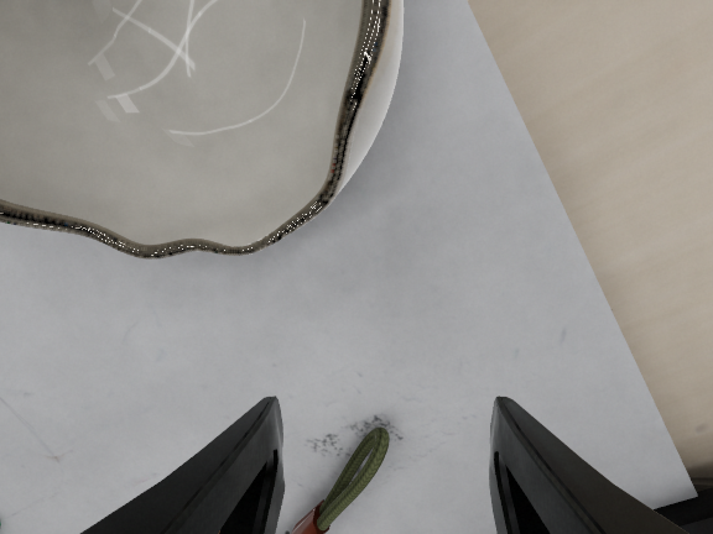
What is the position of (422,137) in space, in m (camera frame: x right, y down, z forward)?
(0.028, -0.053, 0.156)

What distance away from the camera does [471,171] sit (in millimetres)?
157

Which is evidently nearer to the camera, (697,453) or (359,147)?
(359,147)

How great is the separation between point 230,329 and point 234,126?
0.327 feet

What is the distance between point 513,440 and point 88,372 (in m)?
0.238

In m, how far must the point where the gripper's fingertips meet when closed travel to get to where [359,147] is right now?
0.070

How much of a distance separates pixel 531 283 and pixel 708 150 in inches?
3.77

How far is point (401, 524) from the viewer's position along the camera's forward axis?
8.97 inches

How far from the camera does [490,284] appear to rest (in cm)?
17.1

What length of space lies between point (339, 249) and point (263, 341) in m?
0.066

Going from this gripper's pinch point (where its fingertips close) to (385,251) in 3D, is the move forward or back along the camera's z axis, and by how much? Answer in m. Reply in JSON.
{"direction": "forward", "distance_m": 0.080}

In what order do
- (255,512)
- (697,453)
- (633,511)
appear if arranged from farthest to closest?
(697,453), (255,512), (633,511)

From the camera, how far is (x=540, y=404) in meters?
0.187

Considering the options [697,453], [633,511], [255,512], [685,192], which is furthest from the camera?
[697,453]

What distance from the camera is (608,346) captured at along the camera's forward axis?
0.562 ft

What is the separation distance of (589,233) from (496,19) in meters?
0.104

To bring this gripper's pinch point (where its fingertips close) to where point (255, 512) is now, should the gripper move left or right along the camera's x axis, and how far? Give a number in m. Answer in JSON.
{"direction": "left", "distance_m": 0.028}

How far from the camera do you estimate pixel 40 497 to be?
0.269m

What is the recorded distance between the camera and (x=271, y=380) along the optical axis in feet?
0.682

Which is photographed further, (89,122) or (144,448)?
(144,448)

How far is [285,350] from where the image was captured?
0.200 metres

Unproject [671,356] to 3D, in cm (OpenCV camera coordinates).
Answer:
(16.5, 4.7, 18.9)

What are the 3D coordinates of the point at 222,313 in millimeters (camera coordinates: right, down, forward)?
(-67, 24, 199)

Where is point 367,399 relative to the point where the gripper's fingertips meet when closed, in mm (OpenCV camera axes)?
(-1, 33, 108)

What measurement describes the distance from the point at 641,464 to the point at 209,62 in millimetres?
279

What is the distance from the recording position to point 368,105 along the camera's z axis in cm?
8.8

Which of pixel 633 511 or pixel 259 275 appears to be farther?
pixel 259 275
